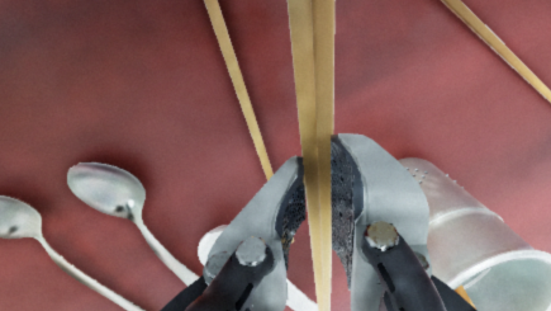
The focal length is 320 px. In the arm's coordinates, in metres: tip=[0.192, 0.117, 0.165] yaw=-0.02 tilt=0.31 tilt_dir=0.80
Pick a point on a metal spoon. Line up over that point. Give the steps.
Metal spoon: pixel (107, 189)
Where the gripper would land: (289, 93)
Offset right in the picture ≈ -0.124 m
Offset up in the picture ≈ -0.052 m
Picture right, in the arm's axes = (cos(yaw), sin(yaw)) = (cos(-0.02), sin(-0.02)) = (1.000, -0.020)
Picture up, in the arm's axes = (-sin(yaw), cos(yaw)) = (0.020, 1.000)
Move = offset right × picture right + offset up × picture up = -0.124 × (1.000, -0.020) + (-0.052) × (0.020, 1.000) = (-0.125, -0.050) m
Goal = tip + move = (0.192, 0.117) + (-0.125, -0.050) = (0.067, 0.067) m
Distance to move = √((-0.125)² + (-0.050)²) = 0.135 m
Lined up before moving (within 0.02 m)? 0.135 ≥ 0.02, so no
